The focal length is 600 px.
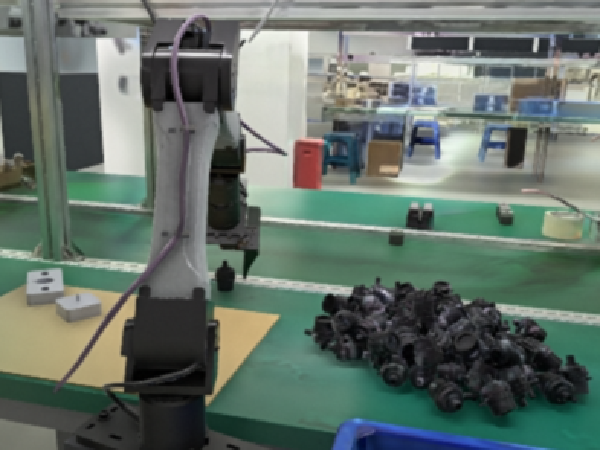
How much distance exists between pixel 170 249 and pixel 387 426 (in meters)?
0.29

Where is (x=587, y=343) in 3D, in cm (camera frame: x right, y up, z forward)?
(41.5, -17.2, 88.5)

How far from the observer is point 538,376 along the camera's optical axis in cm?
74.2

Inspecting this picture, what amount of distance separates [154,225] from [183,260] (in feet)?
0.15

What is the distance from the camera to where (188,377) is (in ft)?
1.86

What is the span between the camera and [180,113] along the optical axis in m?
0.58

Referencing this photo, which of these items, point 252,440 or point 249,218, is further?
point 249,218

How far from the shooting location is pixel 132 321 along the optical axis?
22.50 inches

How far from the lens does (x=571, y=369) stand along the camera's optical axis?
0.72 metres

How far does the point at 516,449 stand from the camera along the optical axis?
1.951ft

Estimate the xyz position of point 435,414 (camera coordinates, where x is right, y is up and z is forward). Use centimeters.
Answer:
(15.4, -21.5, 69.0)

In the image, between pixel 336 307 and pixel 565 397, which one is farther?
pixel 336 307

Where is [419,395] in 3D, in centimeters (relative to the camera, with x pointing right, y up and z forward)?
(14.2, -20.5, 72.7)

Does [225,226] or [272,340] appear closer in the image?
[272,340]

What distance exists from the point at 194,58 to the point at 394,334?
40.3 cm

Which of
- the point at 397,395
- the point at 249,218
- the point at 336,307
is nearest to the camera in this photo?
the point at 397,395

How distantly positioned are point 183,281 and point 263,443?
0.745 feet

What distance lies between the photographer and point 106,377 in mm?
732

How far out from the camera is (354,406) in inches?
27.48

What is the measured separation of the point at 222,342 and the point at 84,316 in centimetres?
22.1

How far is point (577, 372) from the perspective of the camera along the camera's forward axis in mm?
721

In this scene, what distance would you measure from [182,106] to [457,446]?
1.406ft

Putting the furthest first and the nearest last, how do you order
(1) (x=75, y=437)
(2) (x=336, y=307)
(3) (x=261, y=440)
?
1. (2) (x=336, y=307)
2. (3) (x=261, y=440)
3. (1) (x=75, y=437)
